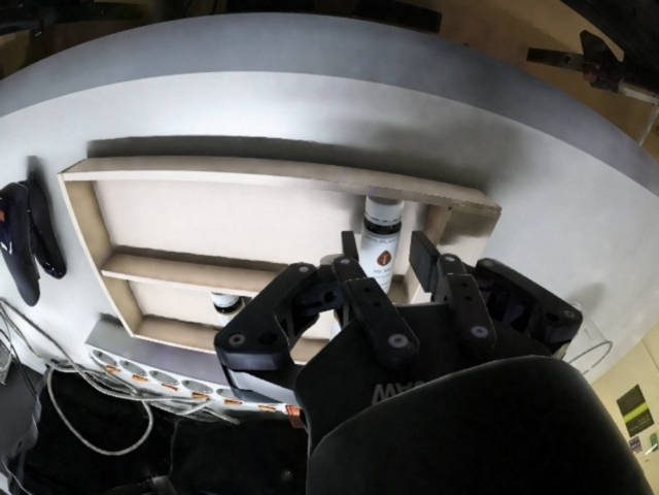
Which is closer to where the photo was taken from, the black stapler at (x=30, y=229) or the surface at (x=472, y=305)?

surface at (x=472, y=305)

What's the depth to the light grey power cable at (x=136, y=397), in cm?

39

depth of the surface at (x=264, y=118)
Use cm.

14

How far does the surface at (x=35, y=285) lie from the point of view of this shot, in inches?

6

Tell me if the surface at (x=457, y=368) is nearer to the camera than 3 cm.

no

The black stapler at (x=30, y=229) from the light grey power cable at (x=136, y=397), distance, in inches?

15

